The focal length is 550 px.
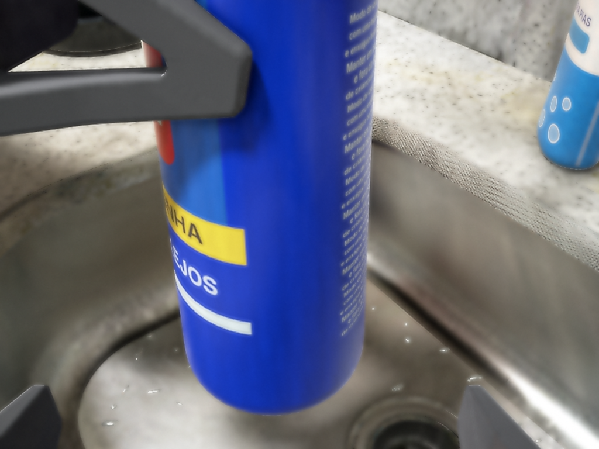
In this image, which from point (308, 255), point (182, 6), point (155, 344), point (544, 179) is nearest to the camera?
point (182, 6)

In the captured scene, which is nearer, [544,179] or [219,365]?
[219,365]

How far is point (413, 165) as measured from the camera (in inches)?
15.70

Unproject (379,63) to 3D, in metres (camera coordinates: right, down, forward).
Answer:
(0.068, -0.137, 0.470)

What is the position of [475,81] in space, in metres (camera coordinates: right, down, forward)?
(0.141, -0.115, 0.443)

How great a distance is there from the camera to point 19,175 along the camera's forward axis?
0.347 meters

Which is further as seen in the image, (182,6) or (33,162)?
(33,162)

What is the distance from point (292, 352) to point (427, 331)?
28.4cm

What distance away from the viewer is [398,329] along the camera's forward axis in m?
0.429

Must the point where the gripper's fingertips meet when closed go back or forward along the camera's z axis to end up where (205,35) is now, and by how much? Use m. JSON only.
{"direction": "back", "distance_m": 0.023}

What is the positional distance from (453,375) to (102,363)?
255 millimetres

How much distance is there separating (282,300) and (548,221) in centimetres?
23.0

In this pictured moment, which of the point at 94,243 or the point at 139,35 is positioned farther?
the point at 94,243

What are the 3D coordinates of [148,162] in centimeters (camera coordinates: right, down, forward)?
(-10.1, -4.1, 37.1)

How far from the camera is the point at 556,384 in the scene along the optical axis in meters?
0.370

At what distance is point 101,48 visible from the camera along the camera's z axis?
479mm

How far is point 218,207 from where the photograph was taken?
13.0cm

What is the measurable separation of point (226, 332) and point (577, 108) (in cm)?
26.5

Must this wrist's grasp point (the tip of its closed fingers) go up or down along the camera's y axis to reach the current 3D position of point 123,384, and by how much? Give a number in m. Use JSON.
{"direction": "down", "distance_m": 0.074}

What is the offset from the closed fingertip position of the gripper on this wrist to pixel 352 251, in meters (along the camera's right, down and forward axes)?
(0.024, -0.032, 0.030)

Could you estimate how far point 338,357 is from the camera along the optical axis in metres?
0.174

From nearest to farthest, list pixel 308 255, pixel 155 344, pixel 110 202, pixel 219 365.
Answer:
pixel 308 255 < pixel 219 365 < pixel 110 202 < pixel 155 344

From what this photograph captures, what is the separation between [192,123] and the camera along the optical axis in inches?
4.68

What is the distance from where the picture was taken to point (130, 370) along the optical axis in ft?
1.309

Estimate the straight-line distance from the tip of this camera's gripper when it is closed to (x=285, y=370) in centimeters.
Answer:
4.4

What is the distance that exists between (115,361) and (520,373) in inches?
11.42

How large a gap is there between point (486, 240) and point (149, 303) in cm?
25.8
